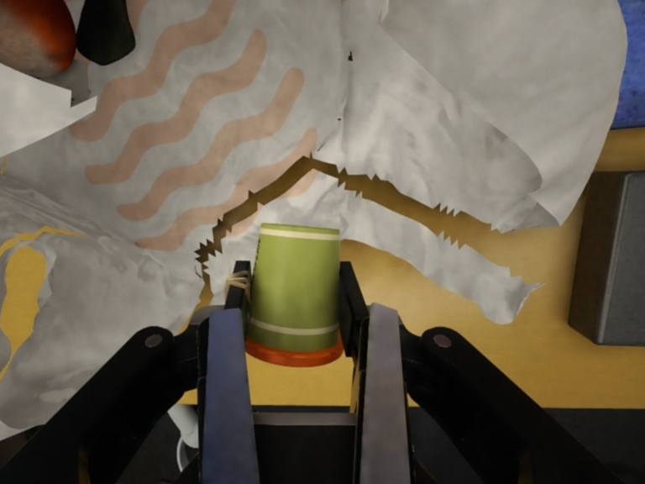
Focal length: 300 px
Estimate the real-world distance between the dark grey eraser at <619, 301> and the green container at <305, 297>. Give it in inches. Digits only.
=> 9.6
i need the depth for the green container at <305, 297>
Give it in inches. Digits only.
=> 4.7
Where along the depth axis is the dark grey eraser at <619, 301>, counting from the camera? Give it in inches. Digits only.
=> 9.5
